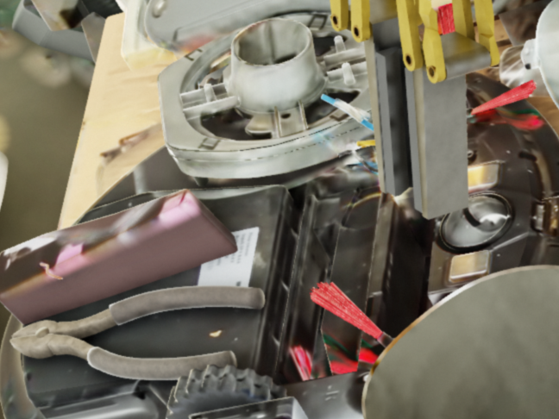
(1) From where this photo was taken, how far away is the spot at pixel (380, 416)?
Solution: I'd estimate 1.42 m.
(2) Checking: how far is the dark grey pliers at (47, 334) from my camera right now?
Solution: Depth: 1.65 m.
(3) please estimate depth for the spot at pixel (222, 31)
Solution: I'd say 1.77 m.
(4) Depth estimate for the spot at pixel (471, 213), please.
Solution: Maybe 1.59 m.
